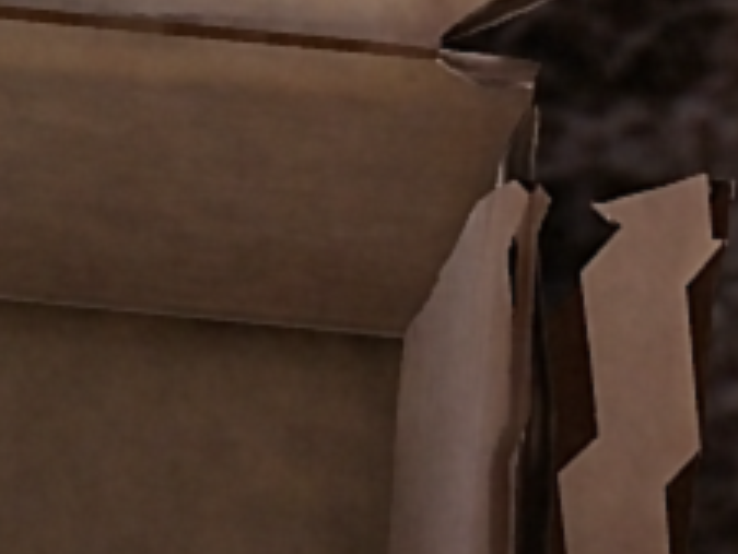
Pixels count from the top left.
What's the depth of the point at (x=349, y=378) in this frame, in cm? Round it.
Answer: 14 centimeters
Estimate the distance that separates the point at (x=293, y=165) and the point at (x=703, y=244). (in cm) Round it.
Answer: 2 centimeters
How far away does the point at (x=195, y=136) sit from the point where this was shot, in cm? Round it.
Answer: 10 centimeters
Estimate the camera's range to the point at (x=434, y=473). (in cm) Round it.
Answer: 10 centimeters
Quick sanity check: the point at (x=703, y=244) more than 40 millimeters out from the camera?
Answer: yes
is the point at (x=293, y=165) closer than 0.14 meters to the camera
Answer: yes
